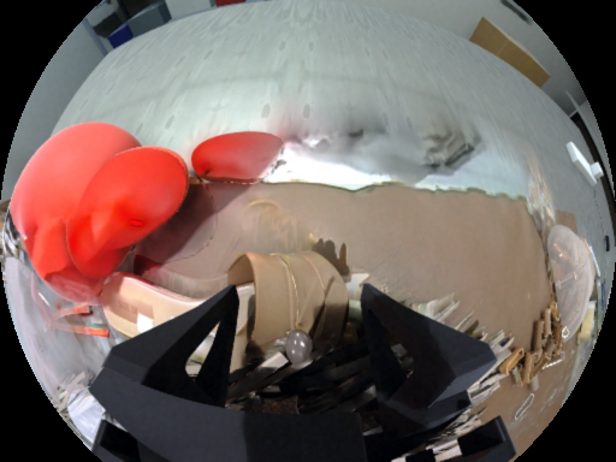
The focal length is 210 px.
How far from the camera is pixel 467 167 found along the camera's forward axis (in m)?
0.181

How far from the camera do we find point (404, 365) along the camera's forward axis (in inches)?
3.91

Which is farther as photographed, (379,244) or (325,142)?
(325,142)

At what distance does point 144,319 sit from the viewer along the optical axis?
0.393 feet

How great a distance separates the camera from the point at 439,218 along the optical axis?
0.162m

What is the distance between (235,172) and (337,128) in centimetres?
10.3

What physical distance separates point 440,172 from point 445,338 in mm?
180

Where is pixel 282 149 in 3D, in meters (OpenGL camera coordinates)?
(-0.023, 0.071, -0.177)

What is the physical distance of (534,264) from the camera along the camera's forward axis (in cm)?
15.4

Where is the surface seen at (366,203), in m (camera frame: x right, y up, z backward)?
(0.046, 0.021, -0.163)

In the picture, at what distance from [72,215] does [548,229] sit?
0.539 m

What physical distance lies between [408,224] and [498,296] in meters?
0.133

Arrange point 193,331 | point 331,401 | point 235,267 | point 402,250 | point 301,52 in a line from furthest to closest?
point 301,52, point 402,250, point 235,267, point 331,401, point 193,331

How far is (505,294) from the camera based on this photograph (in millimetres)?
147

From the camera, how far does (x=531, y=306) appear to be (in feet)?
0.466

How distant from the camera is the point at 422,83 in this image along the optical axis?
21.2 cm

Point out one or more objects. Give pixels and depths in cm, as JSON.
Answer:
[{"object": "red plastic bag", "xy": [76, 172], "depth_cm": 9.2}]

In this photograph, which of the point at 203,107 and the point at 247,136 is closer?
the point at 247,136
